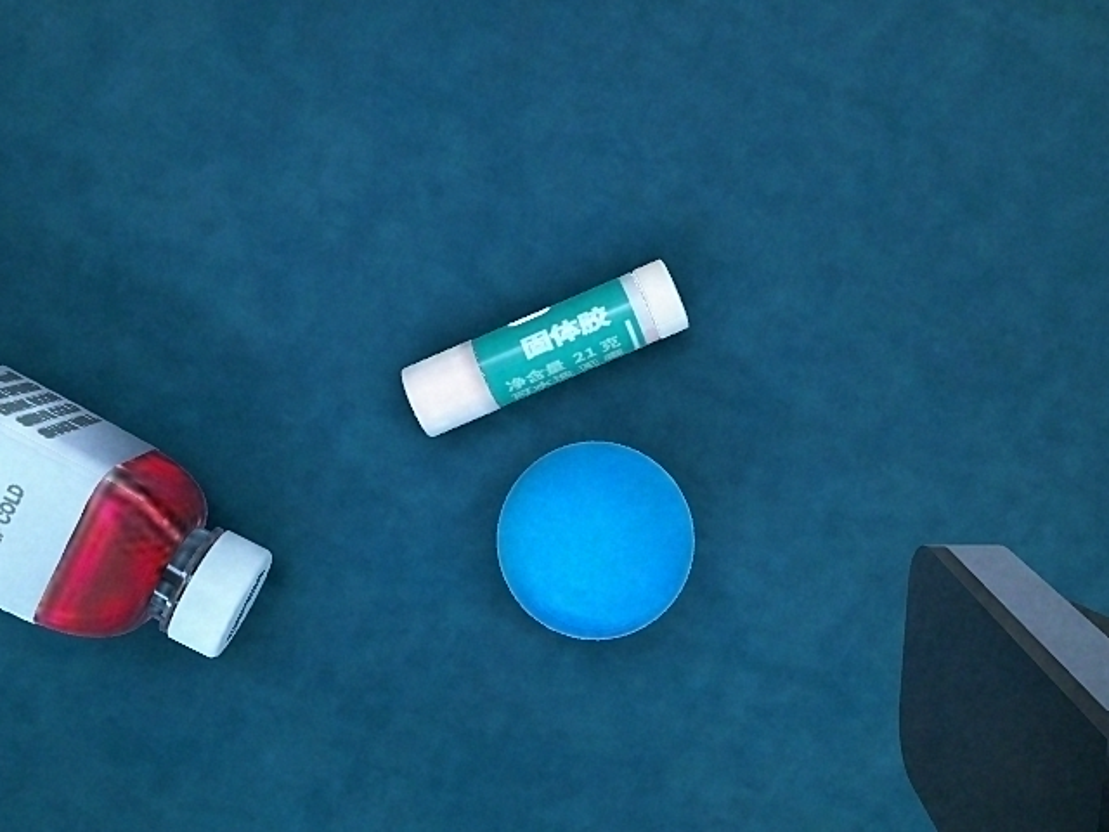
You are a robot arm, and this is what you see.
<question>I need the width of the blue ball near (603, 567). No need to be exact.</question>
<answer>6 cm</answer>
<question>Checking: how far is the blue ball near (603, 567) from my camera right now? No need to be exact.</question>
<answer>35 cm</answer>
<question>How far does the glue stick near (531, 354) extend at its longest? No need to be exact.</question>
<answer>7 cm</answer>
<question>Would the glue stick near (531, 354) go between two walls 1 cm apart?</question>
<answer>No</answer>
